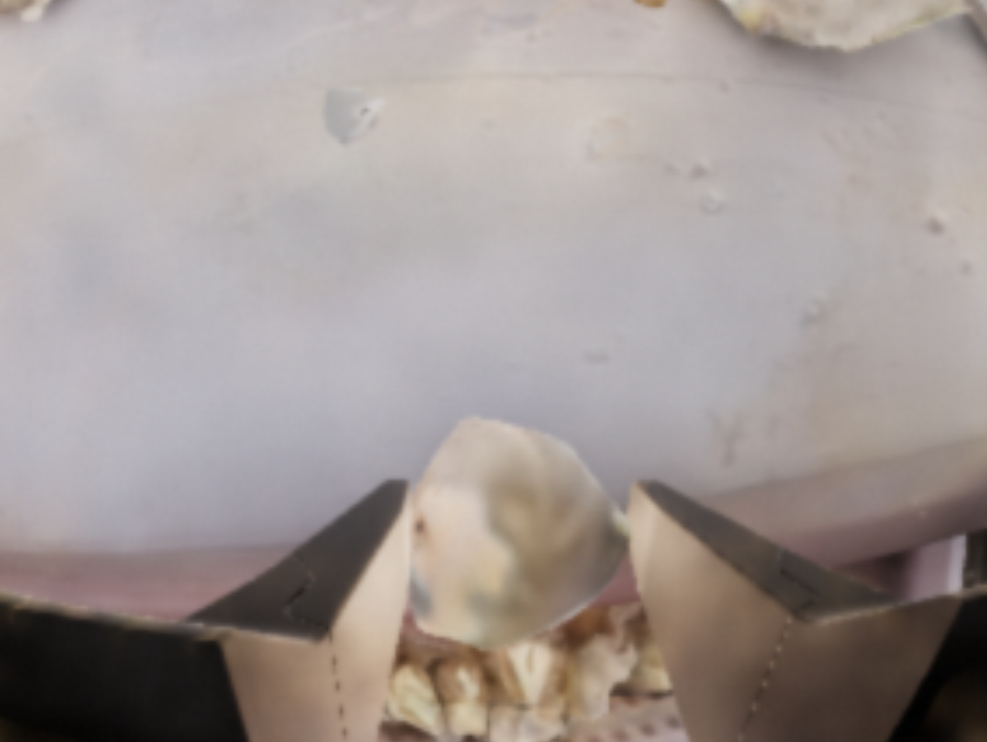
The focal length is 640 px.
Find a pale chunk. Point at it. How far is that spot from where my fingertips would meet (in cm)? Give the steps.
Where the fingertips would meet: at (514, 508), depth ≈ 11.2 cm
Pale chunk: at (491, 547), depth ≈ 10.4 cm
Forward = object depth − fingertip depth = 10.4 − 11.2 = -0.8 cm
Right of the fingertips ≈ -0.4 cm
Down from the fingertips ≈ 0.5 cm
Distance = √(forward² + right² + down²) = √((-0.8)² + (-0.4)² + 0.5²) = 1.0 cm
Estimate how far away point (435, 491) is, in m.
0.108
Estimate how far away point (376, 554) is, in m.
0.078
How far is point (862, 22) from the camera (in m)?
0.147
